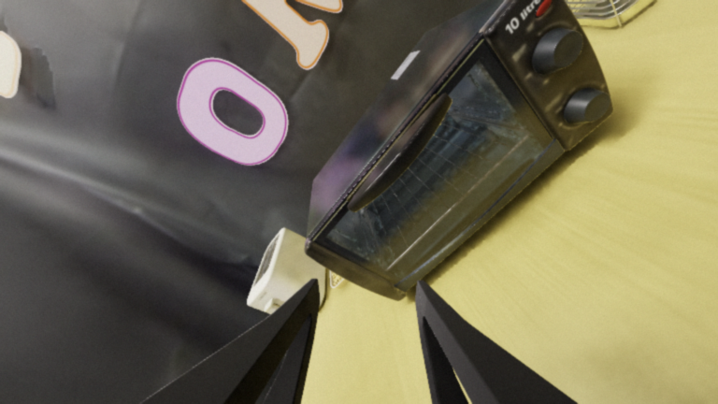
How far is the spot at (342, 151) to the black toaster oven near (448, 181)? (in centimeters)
Around 19.8 cm
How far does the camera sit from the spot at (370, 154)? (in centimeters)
Around 26.7 cm
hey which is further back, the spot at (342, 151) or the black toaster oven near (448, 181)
The spot at (342, 151)
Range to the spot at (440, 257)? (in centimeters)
Around 32.3 cm
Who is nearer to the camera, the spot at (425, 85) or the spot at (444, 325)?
The spot at (444, 325)
